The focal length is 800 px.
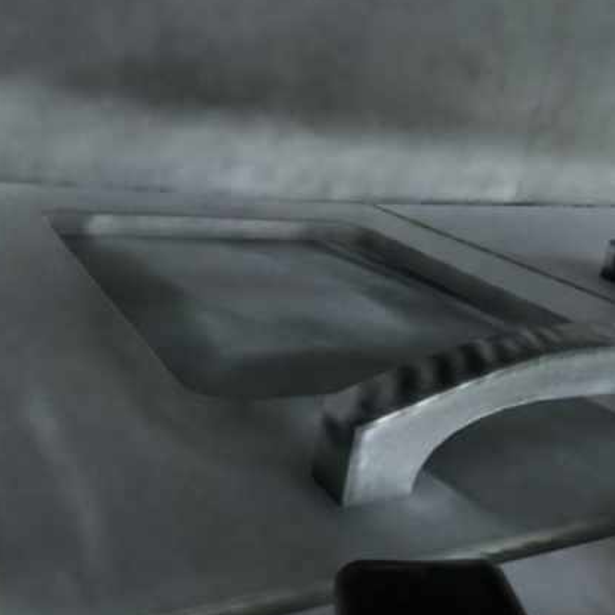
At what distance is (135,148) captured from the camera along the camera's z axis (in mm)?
432

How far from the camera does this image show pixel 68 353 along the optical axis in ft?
0.629

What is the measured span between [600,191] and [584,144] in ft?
0.149

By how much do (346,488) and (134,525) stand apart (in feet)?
0.124

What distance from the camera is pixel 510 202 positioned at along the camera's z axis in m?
0.576

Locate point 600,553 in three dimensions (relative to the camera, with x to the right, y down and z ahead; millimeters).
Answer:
(53, 44, 146)

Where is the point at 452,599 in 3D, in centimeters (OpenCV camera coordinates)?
(1.0, 2.0, 5.4)

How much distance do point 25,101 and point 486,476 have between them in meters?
0.322

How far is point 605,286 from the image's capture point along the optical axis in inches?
13.55

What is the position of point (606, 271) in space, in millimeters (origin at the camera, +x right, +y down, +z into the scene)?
(131, -16, 356)

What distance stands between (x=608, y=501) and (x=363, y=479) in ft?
0.176

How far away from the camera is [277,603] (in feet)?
0.400

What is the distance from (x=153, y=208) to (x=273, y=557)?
0.818 ft

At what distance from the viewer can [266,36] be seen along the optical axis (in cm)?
44.5

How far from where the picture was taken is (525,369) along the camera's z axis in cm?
15.7

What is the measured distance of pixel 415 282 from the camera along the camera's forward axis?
0.334 metres

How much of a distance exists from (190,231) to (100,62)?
0.398 feet

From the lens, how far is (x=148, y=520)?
13.3 cm
